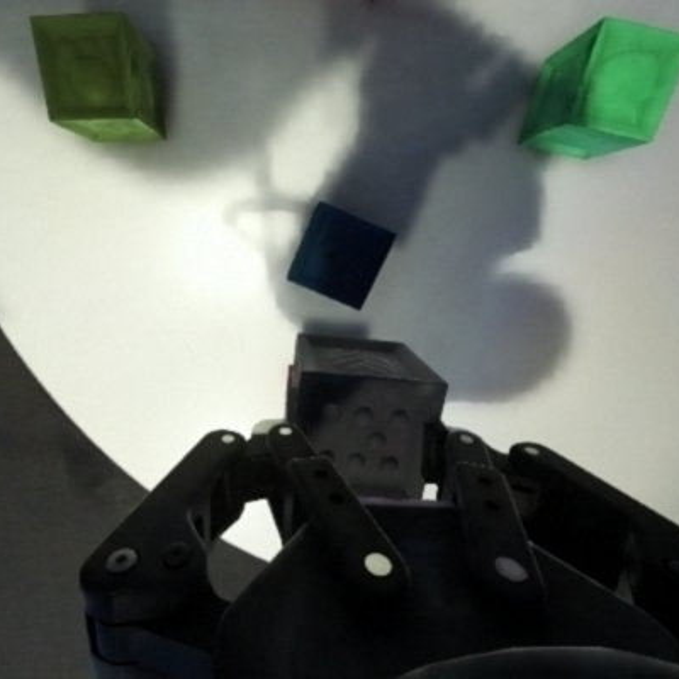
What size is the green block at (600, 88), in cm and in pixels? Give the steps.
Actual size ≈ 7.9 cm
Endpoints: (541, 69), (665, 110)
Size in the image = √((665 - 541)² + (110 - 69)²) = 131 px
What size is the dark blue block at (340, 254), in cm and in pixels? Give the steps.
Actual size ≈ 5.3 cm
Endpoints: (323, 295), (357, 217)
Size in the image = √((357 - 323)² + (295 - 217)²) = 85 px
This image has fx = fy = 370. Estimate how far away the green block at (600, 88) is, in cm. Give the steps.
Depth = focal length · actual size / size in the image = 370 · 7.9 / 131 = 22.3 cm
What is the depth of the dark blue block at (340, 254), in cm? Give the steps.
Depth = focal length · actual size / size in the image = 370 · 5.3 / 85 = 23.1 cm
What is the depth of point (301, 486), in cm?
9.1
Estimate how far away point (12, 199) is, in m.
0.287
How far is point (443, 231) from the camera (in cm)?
28.9
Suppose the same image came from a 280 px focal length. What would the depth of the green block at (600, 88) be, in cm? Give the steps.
Depth = focal length · actual size / size in the image = 280 · 7.9 / 131 = 16.9 cm
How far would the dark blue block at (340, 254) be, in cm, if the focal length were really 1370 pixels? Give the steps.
Depth = focal length · actual size / size in the image = 1370 · 5.3 / 85 = 85.4 cm
